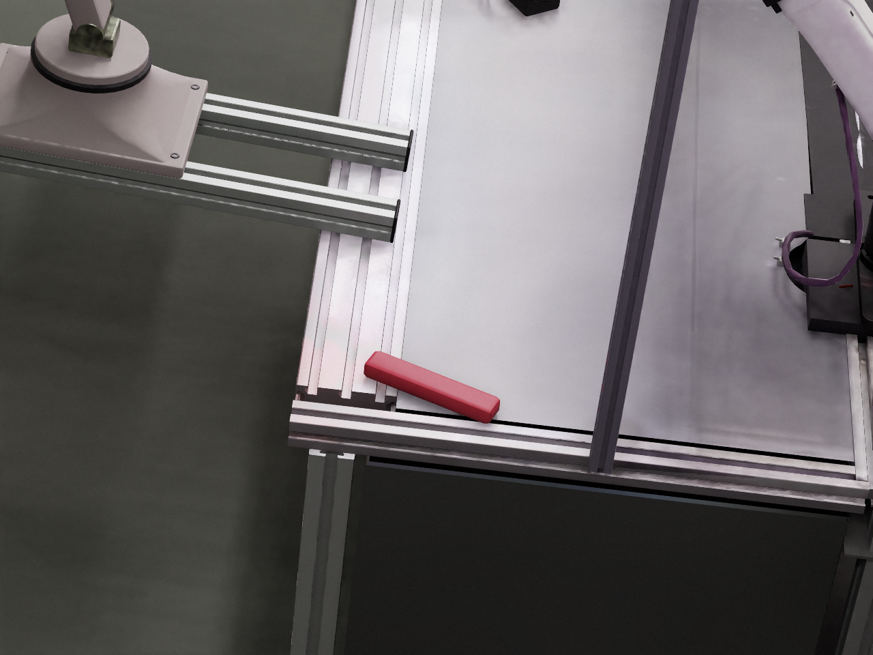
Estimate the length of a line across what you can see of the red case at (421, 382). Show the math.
Physical size ≈ 12.7 cm
Opposite edges: (366, 361), (497, 412)
Size in the image = √((497 − 366)² + (412 − 361)²) = 141 px
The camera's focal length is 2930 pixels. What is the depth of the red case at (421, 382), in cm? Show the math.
Depth = focal length × physical size / size in the image = 2930 × 12.7 / 141 = 263.9 cm
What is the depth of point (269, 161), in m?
4.396
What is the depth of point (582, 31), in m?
3.059
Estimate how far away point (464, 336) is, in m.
2.654
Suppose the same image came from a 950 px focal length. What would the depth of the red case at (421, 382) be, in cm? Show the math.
Depth = focal length × physical size / size in the image = 950 × 12.7 / 141 = 85.6 cm
